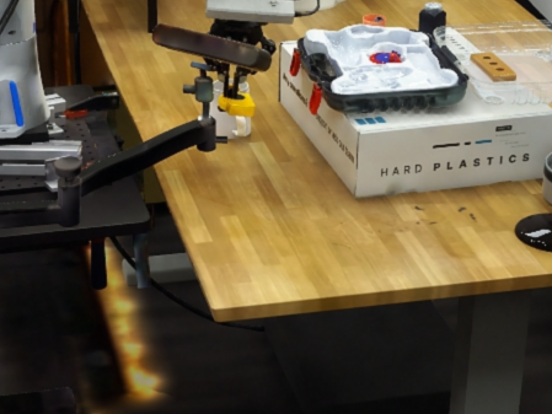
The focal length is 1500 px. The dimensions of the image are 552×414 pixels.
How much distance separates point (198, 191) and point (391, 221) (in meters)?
0.31

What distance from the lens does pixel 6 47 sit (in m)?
2.31

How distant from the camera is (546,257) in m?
2.17

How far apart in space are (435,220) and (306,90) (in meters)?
0.38

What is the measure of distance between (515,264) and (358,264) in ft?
0.73

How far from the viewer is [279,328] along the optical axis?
3224mm

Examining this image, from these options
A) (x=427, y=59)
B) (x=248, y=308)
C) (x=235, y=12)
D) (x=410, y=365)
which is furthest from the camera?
(x=410, y=365)

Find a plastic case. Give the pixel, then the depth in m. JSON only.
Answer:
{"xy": [531, 58], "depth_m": 2.591}

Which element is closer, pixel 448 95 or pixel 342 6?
pixel 448 95

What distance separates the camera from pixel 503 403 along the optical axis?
233.6cm

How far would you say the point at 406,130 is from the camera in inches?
90.81

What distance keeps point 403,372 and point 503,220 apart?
85.5 centimetres

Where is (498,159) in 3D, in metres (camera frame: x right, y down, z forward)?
(0.350, -0.075, 2.377)

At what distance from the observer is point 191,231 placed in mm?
2227

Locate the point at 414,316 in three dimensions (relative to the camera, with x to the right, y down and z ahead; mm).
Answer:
(302, 238, 3277)

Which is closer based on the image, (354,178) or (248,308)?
(248,308)

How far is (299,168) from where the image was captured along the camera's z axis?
2436 mm

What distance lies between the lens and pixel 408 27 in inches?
120.78

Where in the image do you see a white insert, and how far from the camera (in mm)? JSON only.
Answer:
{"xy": [416, 55], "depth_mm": 2465}
